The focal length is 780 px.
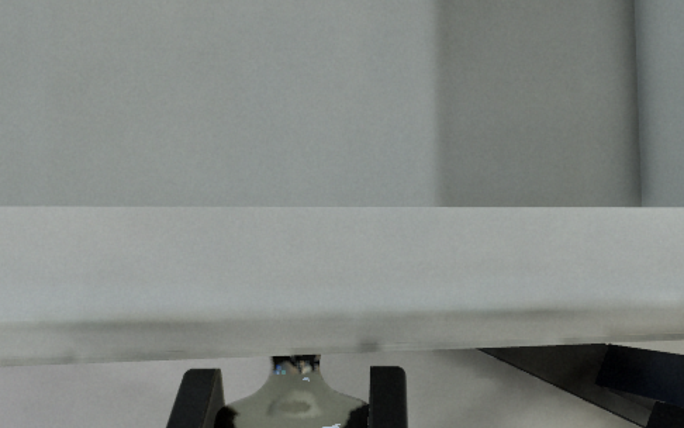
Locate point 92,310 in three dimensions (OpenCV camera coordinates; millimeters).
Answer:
(-24, 9, 77)

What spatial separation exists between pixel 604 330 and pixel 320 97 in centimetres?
12.9

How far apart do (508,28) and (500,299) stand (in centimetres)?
15.3

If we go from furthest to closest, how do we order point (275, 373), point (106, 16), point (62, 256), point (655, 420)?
point (655, 420), point (106, 16), point (275, 373), point (62, 256)

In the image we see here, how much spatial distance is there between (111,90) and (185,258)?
0.439ft

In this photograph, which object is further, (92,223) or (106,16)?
(106,16)

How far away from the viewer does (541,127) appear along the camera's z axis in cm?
22.0

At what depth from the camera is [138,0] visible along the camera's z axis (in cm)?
20.3

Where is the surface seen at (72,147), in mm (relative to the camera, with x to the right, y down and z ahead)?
(-67, -17, 197)

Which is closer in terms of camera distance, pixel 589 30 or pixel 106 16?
pixel 106 16

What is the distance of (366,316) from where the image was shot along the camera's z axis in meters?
0.08

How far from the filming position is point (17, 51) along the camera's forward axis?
197mm

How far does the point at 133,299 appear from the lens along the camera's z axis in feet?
0.25

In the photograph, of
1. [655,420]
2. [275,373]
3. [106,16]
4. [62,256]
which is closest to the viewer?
[62,256]

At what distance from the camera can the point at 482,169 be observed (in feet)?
0.71

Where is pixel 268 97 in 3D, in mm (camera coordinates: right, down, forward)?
(-19, -30, 207)

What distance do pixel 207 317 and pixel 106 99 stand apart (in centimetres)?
13.5

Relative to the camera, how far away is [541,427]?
0.98 meters

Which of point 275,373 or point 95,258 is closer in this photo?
point 95,258

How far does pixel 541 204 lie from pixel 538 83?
3.5 cm

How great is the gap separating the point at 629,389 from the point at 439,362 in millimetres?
229

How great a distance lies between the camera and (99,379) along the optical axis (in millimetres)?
889

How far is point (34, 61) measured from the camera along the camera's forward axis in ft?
0.65
